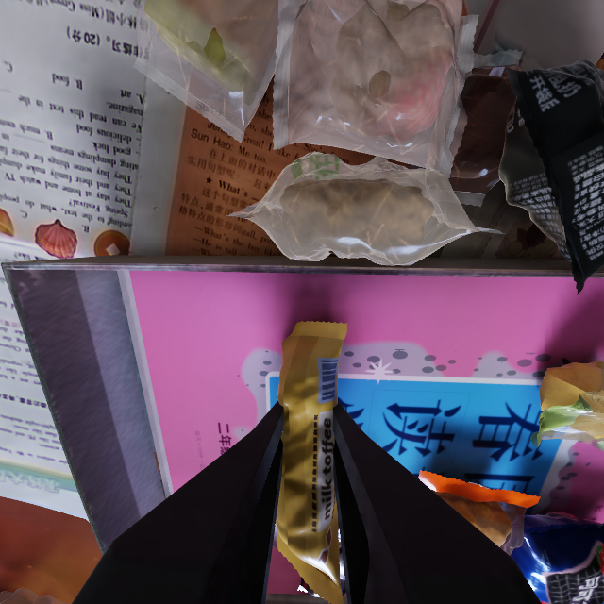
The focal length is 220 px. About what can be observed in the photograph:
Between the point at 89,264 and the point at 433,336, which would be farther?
the point at 433,336

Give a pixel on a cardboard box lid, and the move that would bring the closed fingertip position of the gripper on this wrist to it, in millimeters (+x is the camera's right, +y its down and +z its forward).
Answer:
(84, 318), offset (-97, -45, -12)

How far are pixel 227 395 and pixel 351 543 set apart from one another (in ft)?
0.26

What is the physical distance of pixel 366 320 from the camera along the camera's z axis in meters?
0.11

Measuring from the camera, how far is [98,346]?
10.4 cm

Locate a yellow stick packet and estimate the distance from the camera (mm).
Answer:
(309,457), 90 mm

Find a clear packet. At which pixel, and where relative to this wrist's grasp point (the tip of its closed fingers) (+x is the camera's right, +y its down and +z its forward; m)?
(310,209), offset (-0.001, -0.079, -0.046)

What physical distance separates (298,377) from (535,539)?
0.512ft

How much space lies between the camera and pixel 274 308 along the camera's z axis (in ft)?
0.35

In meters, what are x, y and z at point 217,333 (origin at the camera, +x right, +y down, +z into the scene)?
(-0.042, 0.016, 0.111)

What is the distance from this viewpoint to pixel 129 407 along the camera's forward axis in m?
0.12

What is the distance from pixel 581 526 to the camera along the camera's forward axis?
117 mm

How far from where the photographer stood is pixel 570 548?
0.375 ft

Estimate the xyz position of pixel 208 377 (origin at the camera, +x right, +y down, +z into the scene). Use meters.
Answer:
(-0.050, 0.040, 0.119)

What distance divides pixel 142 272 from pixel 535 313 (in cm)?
18.3

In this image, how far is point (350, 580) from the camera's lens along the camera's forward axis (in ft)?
0.21

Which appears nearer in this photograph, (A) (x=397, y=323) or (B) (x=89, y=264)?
(B) (x=89, y=264)

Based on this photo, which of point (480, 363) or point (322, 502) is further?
point (480, 363)

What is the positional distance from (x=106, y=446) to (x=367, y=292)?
0.484 ft

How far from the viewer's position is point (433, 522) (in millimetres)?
41
